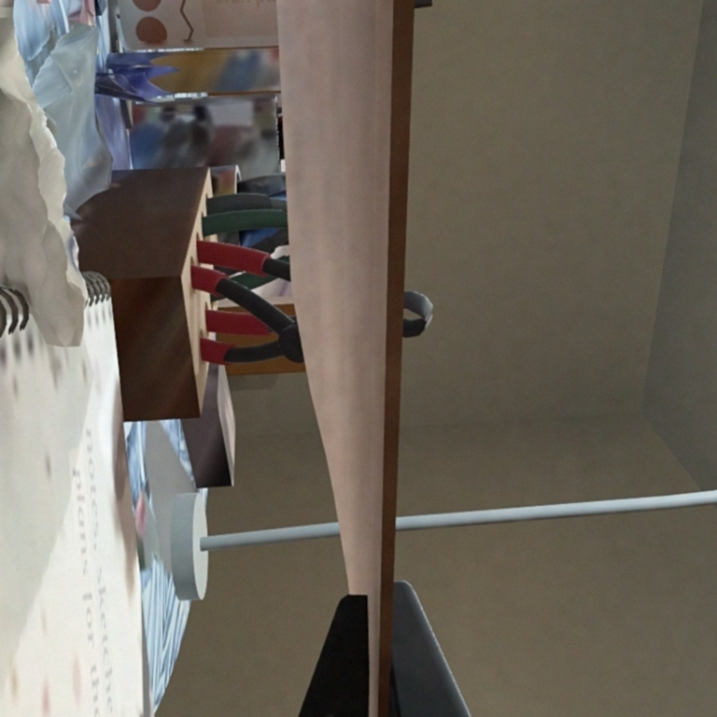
For this image, determine the depth of the red handled pliers located at <289, 337>. Report lengths in mm.
419 millimeters
Give the 3D distance separating the green-handled pliers located at <246, 217> and the red handled pliers located at <289, 337>. Report lengths in mm.
126 millimeters
How far is the pale pinkish sheet located at <348, 330> away from the red-handled nippers located at <222, 257>, in mm?
304 millimeters
What is the distance between the camera and pixel <210, 69>, in mm?
632 millimeters
distance camera the red-handled nippers located at <222, 257>
Report lengths in mm.
461 millimeters
Estimate the true distance between pixel <60, 499> and pixel <333, 152>. Report lengths in mm.
193 millimeters
Looking at this photo, is the pale pinkish sheet located at <348, 330> farther from the camera than pixel <293, 1>? (Y/N)
N
Is the camera more than 300 millimeters away from the green-handled pliers located at <246, 217>? (Y/N)
Y
